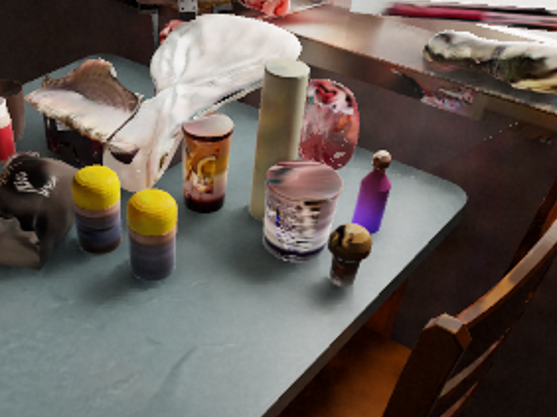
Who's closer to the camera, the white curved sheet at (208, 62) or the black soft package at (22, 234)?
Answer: The black soft package.
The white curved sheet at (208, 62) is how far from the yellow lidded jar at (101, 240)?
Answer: Around 30.8 centimetres.
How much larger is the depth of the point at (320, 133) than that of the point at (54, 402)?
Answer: Around 38.7 centimetres.
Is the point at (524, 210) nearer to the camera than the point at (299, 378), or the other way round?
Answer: The point at (299, 378).
